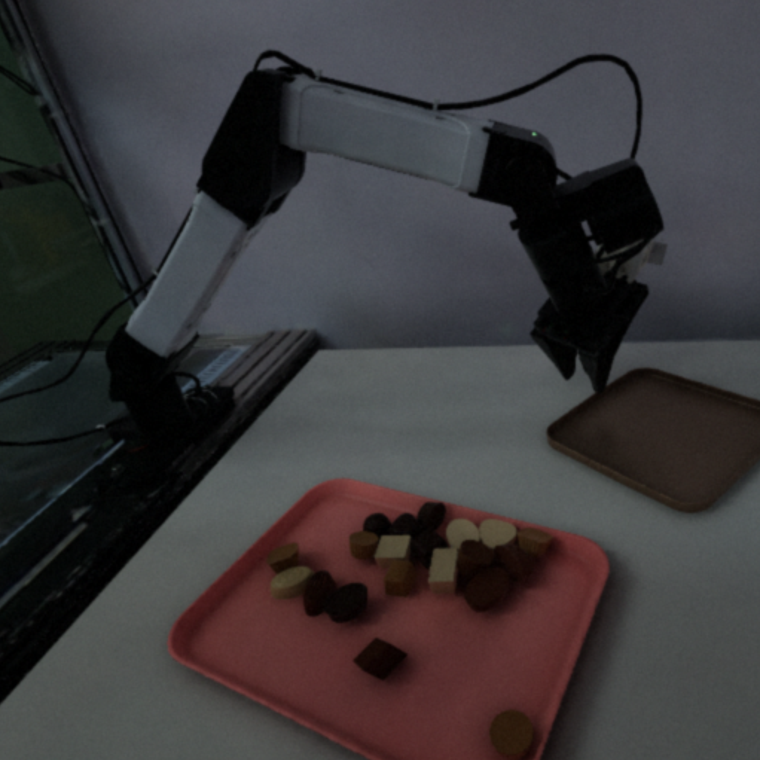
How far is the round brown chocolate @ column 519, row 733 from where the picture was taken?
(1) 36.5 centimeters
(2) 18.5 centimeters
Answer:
1
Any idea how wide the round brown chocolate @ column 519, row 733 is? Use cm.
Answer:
2.6 centimeters
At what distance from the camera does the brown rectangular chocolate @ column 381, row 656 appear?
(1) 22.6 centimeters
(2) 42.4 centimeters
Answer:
2
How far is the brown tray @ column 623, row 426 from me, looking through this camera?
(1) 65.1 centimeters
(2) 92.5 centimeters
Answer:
1
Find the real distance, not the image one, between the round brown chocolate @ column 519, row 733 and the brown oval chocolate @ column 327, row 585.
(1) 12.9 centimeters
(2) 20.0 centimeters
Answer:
2
